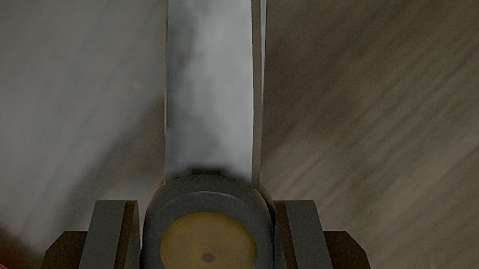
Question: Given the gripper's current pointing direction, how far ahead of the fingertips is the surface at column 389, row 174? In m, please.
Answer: Something like 0.059 m.

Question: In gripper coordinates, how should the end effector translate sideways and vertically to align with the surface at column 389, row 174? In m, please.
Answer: You'd move 0.049 m to the right and 0.021 m down.

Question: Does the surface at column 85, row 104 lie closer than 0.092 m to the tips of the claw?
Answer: Yes

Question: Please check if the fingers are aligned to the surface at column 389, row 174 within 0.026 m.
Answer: No

